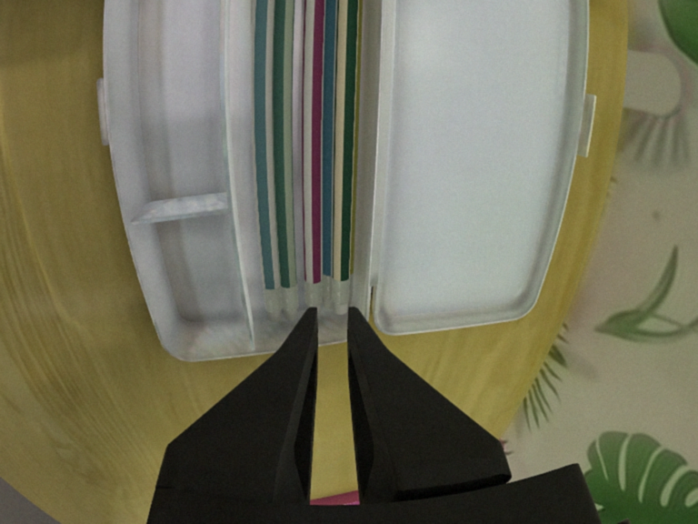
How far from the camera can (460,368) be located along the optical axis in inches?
8.70

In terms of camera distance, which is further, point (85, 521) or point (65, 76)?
point (85, 521)

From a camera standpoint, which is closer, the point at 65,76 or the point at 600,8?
the point at 65,76

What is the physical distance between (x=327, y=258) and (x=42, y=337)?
165 mm

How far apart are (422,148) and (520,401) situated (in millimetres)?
297

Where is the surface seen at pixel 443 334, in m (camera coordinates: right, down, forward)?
(0.059, 0.045, 0.196)

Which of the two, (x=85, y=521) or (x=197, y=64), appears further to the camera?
(x=85, y=521)

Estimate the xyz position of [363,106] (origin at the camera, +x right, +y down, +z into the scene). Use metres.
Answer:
(0.005, -0.055, 0.108)

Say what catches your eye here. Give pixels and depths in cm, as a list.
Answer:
- medium green pencil (284, 216): 12.3 cm
- teal blue pencil (268, 236): 12.5 cm
- dark green pencil (345, 130): 10.8 cm
- magenta pencil (310, 253): 13.4 cm
- white pencil case (478, 225): 13.6 cm

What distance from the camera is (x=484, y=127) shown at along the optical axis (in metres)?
0.115

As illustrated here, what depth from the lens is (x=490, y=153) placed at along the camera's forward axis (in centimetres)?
12.0

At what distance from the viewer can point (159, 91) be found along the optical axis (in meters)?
0.094

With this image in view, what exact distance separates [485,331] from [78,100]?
257 millimetres

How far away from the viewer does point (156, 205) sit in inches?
4.22

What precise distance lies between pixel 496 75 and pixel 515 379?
0.255m

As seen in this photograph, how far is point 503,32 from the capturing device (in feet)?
0.316

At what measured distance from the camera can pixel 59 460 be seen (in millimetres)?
165

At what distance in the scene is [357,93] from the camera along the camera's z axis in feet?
0.356
